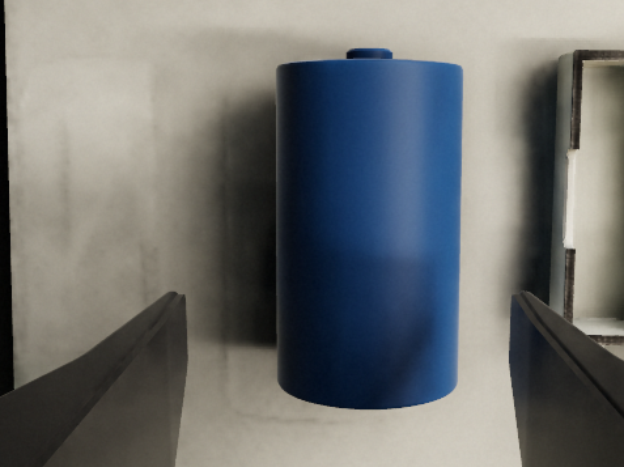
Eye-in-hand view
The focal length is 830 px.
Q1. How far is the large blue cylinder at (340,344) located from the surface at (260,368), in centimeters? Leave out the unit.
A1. 4.0

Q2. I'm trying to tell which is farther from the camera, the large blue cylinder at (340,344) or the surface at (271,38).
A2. surface at (271,38)

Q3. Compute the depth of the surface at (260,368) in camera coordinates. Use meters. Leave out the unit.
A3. 0.174

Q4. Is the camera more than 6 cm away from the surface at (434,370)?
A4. yes

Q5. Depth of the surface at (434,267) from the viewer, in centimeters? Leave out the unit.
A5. 14.0

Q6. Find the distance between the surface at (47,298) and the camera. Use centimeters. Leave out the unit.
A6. 17.6

